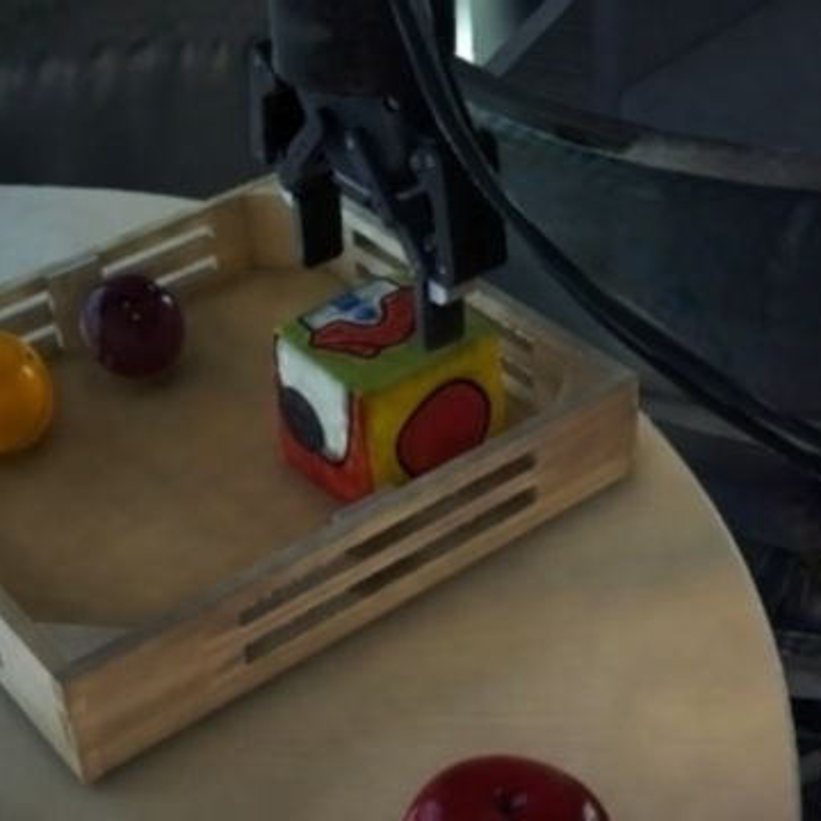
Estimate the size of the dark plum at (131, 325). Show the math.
Real size ≈ 5.5 cm
Endpoints: (95, 289), (173, 367)
Size in the image = sqrt((173 - 95)^2 + (367 - 289)^2) = 110 px
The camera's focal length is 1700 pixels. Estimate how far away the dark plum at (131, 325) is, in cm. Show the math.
Depth = focal length * real size / size in the image = 1700 * 5.5 / 110 = 85.0 cm
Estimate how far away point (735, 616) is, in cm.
72.6
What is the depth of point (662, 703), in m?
0.69
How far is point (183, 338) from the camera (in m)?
0.88
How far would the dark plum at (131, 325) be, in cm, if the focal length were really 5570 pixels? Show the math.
Depth = focal length * real size / size in the image = 5570 * 5.5 / 110 = 278.5 cm
